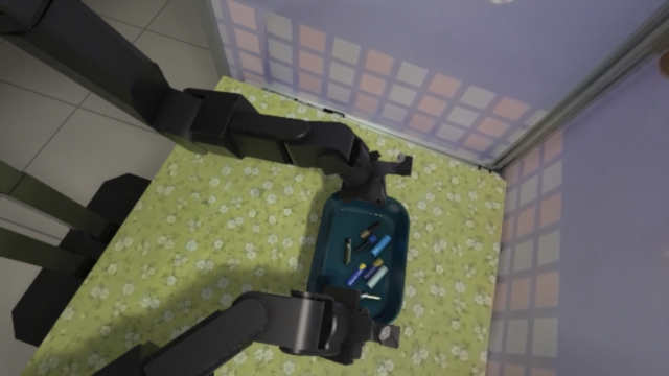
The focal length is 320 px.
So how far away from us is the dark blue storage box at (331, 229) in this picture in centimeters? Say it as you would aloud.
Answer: Sixty-five centimetres.
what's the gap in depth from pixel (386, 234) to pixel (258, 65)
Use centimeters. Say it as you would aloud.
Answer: Fifteen centimetres.
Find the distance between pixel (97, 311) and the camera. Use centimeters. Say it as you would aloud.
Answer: Fifty-nine centimetres.
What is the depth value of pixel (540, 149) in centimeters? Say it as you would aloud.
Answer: Seventy-one centimetres.
